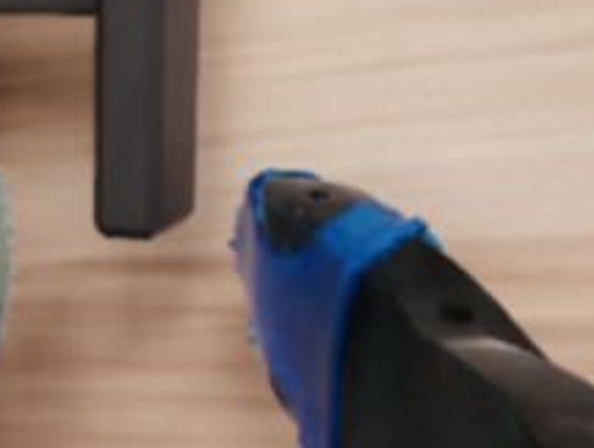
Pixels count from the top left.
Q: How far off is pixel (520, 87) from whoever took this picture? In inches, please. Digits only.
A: 5.6
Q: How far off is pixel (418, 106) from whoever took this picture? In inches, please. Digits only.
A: 5.7
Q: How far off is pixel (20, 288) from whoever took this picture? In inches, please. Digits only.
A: 6.2
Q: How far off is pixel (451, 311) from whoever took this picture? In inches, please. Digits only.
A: 3.4
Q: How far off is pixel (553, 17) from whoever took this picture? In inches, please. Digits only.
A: 5.5
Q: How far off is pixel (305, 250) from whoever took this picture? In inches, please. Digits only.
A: 3.8
